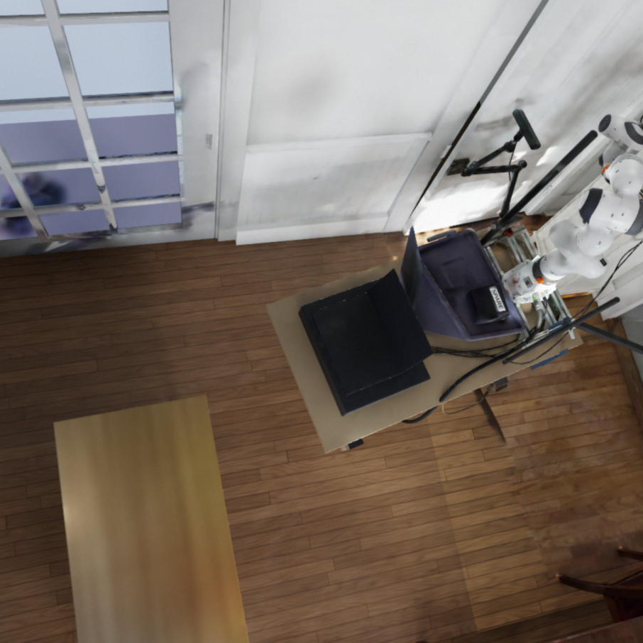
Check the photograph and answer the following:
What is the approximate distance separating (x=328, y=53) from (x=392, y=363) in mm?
1122

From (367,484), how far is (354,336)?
1.03 meters

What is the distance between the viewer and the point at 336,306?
2.62m

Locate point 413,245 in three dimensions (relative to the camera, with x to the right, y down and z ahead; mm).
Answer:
(338, -278, 2527)

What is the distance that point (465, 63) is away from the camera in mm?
2472

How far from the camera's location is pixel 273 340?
11.290 feet

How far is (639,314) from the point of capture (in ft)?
12.78

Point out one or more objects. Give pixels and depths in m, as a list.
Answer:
- box [485,302]: 2.600 m

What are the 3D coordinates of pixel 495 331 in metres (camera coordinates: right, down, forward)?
(0.669, 0.037, 2.652)

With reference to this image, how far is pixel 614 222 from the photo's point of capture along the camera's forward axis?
221.6 centimetres

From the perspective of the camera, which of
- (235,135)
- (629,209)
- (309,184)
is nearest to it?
(629,209)

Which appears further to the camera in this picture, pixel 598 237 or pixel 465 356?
pixel 465 356

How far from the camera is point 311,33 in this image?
2167 mm

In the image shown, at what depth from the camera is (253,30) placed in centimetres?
207.9

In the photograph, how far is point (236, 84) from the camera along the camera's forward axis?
2.32 meters

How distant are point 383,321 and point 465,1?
1.13 meters

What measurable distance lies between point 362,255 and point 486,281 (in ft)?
3.52
